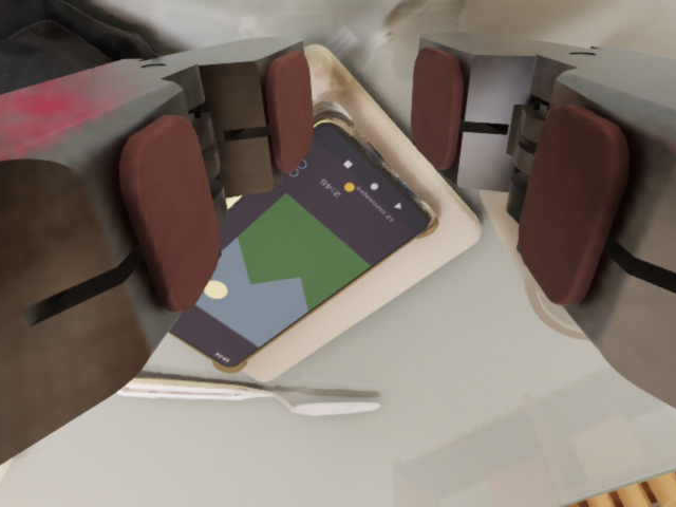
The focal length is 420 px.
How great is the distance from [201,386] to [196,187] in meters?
0.258

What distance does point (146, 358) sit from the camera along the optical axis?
6.4cm

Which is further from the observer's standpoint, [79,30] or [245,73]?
[79,30]

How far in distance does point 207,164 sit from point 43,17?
0.135 m

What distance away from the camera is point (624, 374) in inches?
2.36

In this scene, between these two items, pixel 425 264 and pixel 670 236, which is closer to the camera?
pixel 670 236

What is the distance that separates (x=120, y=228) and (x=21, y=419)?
0.027 metres

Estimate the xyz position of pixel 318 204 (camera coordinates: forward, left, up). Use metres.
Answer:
(0.195, 0.009, 0.023)

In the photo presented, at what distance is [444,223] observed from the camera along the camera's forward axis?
21.0 cm

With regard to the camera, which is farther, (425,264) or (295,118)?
(425,264)

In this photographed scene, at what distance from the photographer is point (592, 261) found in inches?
2.35

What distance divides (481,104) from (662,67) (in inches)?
1.45

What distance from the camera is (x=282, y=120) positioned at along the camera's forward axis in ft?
0.360

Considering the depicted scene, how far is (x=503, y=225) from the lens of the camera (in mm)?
164

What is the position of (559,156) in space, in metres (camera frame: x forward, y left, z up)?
(0.065, -0.035, 0.015)

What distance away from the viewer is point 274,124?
10.8 cm

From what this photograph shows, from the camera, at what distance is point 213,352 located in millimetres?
250
